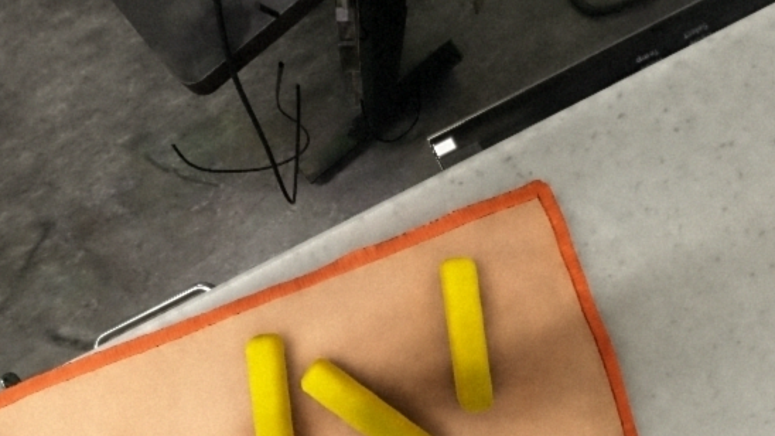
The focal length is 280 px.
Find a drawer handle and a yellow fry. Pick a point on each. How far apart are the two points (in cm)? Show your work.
Drawer handle: pixel (204, 286), depth ≈ 21.8 cm
Yellow fry: pixel (461, 341), depth ≈ 9.5 cm
Gap in the image plane ≈ 15.9 cm
Depth gap = 21.8 − 9.5 = 12.3 cm
Total distance = √(gap in the image plane² + depth gap²) = √(15.9² + 12.3²) = 20.1 cm
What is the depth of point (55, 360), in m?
1.010
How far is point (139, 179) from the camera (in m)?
0.977
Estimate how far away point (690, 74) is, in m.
0.103
